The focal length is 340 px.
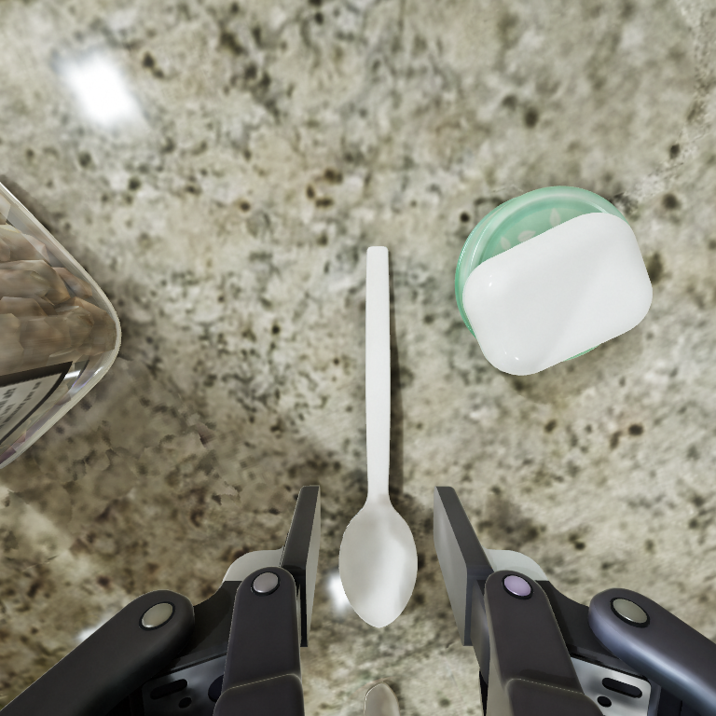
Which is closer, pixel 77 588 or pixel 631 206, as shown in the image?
pixel 631 206

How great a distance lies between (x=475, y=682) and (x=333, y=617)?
87 mm

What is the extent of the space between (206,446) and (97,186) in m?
0.12

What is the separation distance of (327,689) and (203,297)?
215 mm

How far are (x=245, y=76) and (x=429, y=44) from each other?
0.07 metres

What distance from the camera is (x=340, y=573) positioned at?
0.16 metres

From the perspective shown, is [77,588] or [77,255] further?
[77,588]

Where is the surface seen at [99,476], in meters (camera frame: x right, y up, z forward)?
(-0.125, -0.057, 0.163)

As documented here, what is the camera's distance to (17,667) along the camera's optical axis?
0.593ft

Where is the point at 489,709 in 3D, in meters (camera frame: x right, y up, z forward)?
(0.024, -0.063, 0.060)

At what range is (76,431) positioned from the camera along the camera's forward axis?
15.9 cm

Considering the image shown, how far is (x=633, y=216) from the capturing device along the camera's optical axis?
0.14 meters

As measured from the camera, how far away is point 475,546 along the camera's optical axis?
0.08 metres

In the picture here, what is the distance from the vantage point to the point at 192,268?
0.482ft

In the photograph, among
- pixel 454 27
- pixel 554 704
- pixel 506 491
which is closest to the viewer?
pixel 554 704

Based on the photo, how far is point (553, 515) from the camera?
0.17 metres

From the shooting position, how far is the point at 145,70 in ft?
0.44
